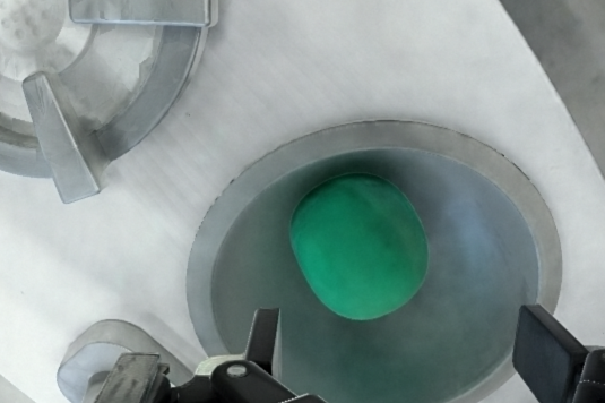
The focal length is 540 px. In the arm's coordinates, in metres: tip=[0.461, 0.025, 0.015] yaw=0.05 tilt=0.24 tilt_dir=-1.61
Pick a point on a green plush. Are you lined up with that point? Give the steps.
Green plush: at (382, 265)
Spot straight below the gripper: (379, 234)
Offset right in the image ≈ 0.002 m
Offset up in the image ≈ -0.011 m
Image right, in the arm's axes = (cos(yaw), sin(yaw)) = (cos(0.05), sin(0.05)) = (0.999, 0.050)
Image up, in the arm's axes = (-sin(yaw), cos(yaw)) = (-0.050, 0.999)
Move = offset right × image right + offset up × image up = 0.002 × (0.999, 0.050) + (-0.011) × (-0.050, 0.999) = (0.003, -0.011) m
Target = tip + move = (0.461, 0.025) + (0.003, -0.011) = (0.464, 0.014) m
Length of the move = √(0.003² + (-0.011)²) = 0.011 m
Lined up (within 0.02 m)? 0.011 < 0.02, so yes
